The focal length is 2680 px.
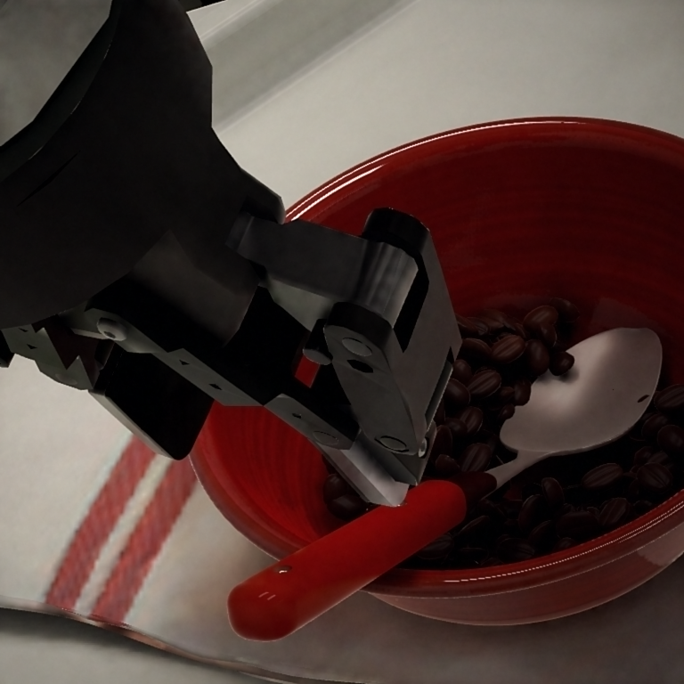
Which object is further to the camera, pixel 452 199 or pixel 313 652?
pixel 452 199

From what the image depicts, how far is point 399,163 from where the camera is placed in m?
0.738

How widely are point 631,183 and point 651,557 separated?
0.117 m

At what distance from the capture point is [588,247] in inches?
29.25

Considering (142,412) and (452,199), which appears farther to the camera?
(452,199)

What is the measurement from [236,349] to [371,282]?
0.053 meters

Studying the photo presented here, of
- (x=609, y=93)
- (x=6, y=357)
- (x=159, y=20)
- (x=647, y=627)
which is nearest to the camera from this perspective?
(x=159, y=20)

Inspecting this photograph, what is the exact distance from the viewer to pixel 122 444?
75.7 cm

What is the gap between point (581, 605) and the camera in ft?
2.188

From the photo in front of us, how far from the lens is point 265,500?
684 mm

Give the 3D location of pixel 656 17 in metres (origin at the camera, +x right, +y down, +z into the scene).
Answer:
(0.100, -0.103, 0.852)

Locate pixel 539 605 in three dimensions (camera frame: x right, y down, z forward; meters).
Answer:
(0.049, 0.065, 0.660)

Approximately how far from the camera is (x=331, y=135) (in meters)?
0.850

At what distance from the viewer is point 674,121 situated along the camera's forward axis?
0.816 meters

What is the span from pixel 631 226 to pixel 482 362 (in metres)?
0.055

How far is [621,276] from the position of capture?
74.2 cm

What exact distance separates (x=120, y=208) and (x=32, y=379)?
1.098 feet
